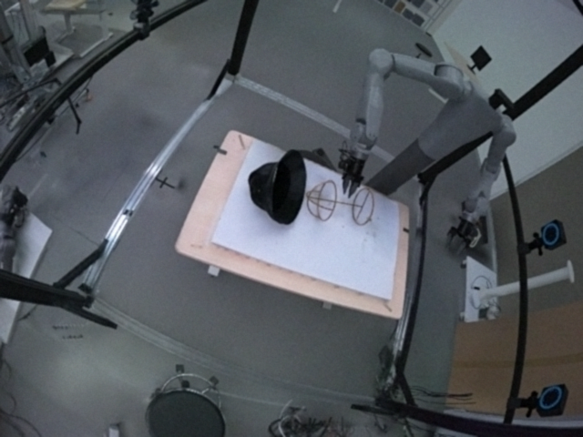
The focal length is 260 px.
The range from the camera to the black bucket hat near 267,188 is 33 in.
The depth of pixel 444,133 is 37 in.
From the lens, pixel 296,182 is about 41 in away.
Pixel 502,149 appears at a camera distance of 36 in.
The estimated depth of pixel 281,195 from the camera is 40 in.
